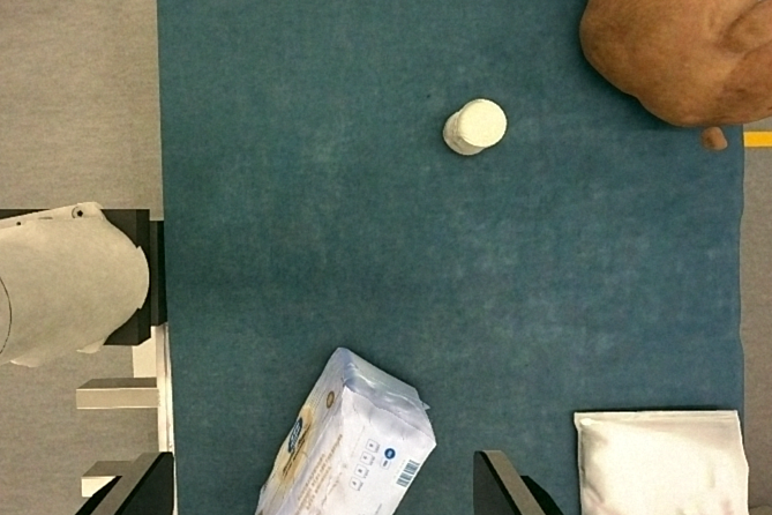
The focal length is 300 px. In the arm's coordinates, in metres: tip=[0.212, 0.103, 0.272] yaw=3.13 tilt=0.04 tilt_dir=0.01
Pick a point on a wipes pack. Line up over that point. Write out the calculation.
Wipes pack: at (362, 468)
Spot straight below the gripper: (347, 271)
Gap right in the picture: about 0.017 m
Gap up in the picture: about -0.171 m
Picture right, in the arm's axes = (cos(yaw), sin(yaw)) = (cos(3.13), sin(3.13)) = (-1.000, 0.012)
Picture up, in the arm's axes = (-sin(yaw), cos(yaw)) = (-0.012, -1.000)
Move = gap right * picture right + gap up * picture up = 0.017 * (-1.000, 0.012) + (-0.171) * (-0.012, -1.000) = (-0.015, 0.171) m
Goal = tip + move = (0.212, 0.103) + (-0.015, 0.171) = (0.197, 0.274) m
Distance to move = sqrt((-0.015)^2 + 0.171^2) = 0.172 m
Lined up already (within 0.02 m)? 0.172 >= 0.02, so no
